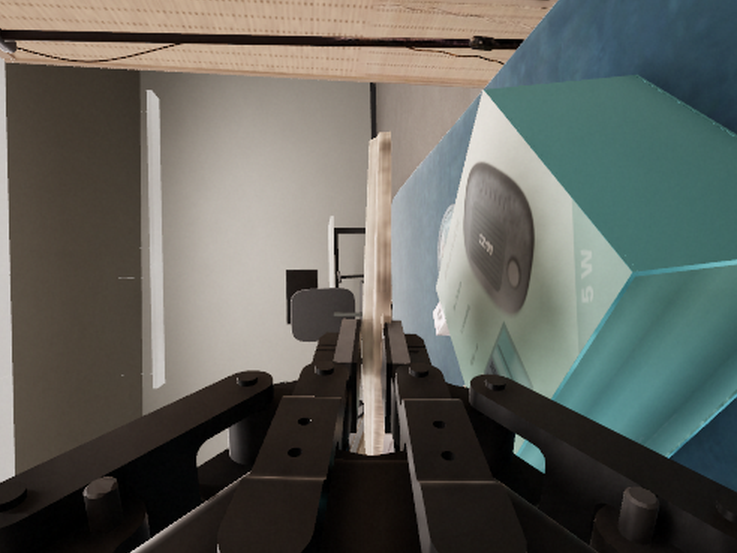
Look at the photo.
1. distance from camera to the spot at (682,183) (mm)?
Maybe 177 mm.
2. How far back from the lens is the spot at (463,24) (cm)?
Approximately 114.8 cm.
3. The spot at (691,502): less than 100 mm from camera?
Yes.
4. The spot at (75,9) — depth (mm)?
I'd estimate 1035 mm.
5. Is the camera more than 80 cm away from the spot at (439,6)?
Yes.
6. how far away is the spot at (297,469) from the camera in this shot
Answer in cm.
7.0 cm.
